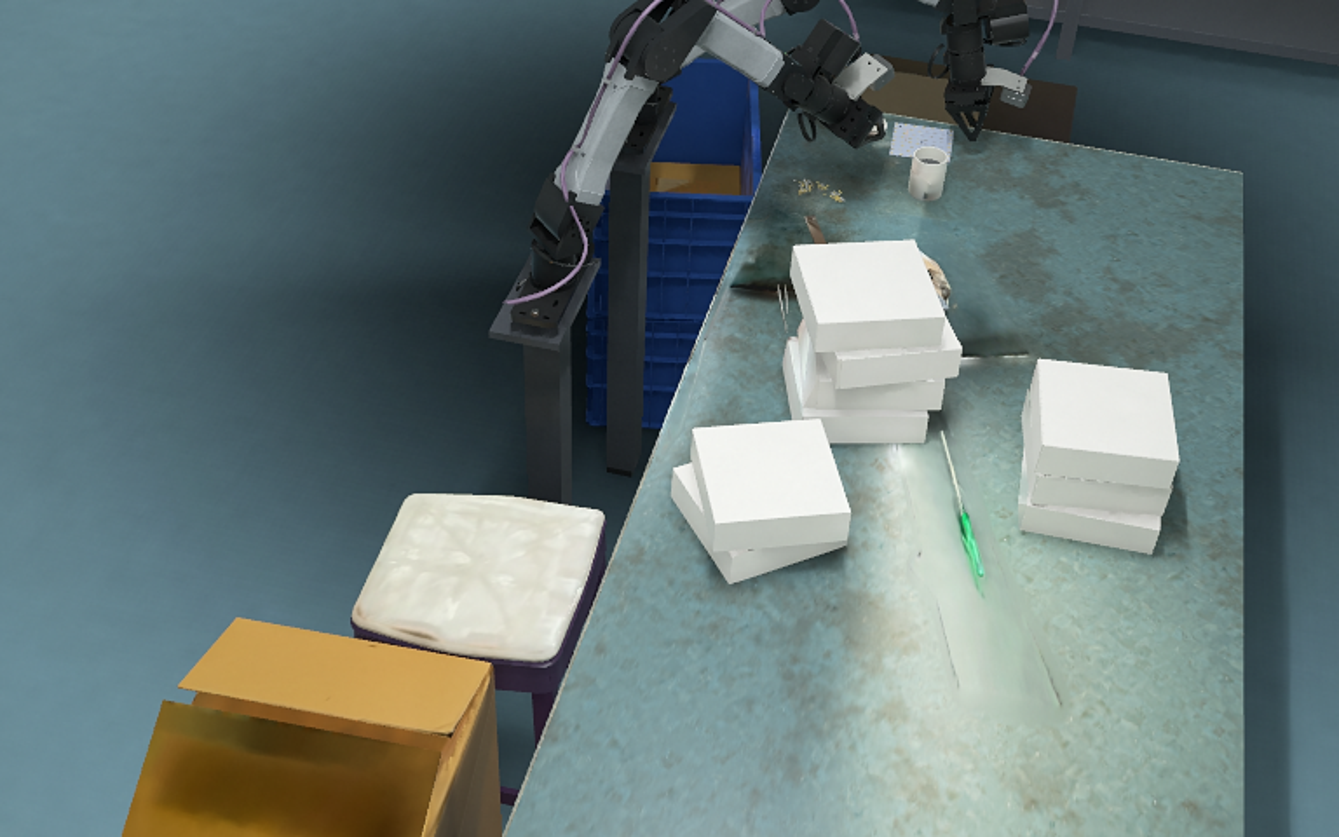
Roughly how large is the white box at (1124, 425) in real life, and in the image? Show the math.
True size ≈ 17.2 cm
Edges: (1032, 415), (1175, 431)
Size in the image = √((1175 − 1032)² + (431 − 415)²) = 144 px
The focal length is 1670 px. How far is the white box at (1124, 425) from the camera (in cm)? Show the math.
Distance from the camera = focal length × true size ÷ size in the image = 1670 × 17.2 ÷ 144 = 199.5 cm
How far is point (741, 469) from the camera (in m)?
2.038
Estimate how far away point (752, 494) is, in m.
2.007
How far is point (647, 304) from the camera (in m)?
3.143
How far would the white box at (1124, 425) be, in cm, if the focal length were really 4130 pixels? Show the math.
Distance from the camera = focal length × true size ÷ size in the image = 4130 × 17.2 ÷ 144 = 493.3 cm
